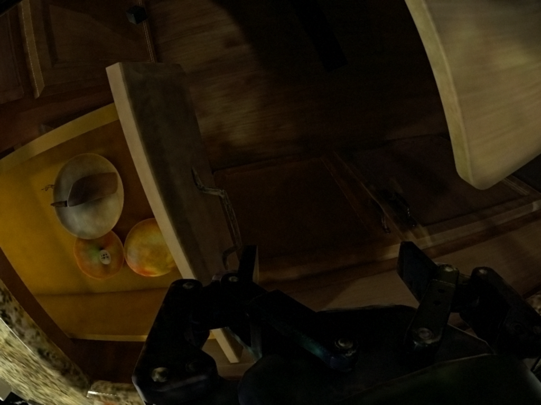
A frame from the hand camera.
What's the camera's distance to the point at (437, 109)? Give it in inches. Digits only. 38.3
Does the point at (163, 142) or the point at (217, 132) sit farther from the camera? point at (217, 132)
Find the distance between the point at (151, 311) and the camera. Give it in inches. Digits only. 12.4
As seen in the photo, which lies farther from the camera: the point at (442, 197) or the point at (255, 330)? point at (442, 197)
